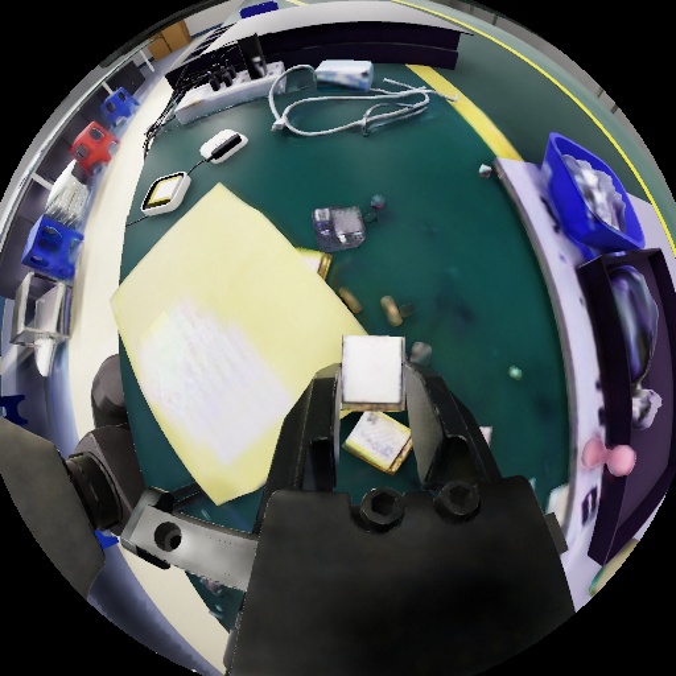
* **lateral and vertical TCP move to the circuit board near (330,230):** Left by 2.3 centimetres and up by 5.3 centimetres
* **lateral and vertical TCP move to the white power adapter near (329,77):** Left by 3.1 centimetres and up by 22.7 centimetres
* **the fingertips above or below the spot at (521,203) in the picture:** Below
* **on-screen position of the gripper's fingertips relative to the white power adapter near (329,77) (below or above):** Below
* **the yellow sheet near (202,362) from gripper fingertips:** 10.6 centimetres
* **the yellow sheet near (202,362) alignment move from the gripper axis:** Left by 10.2 centimetres and down by 1.9 centimetres
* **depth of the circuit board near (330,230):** 14.9 centimetres
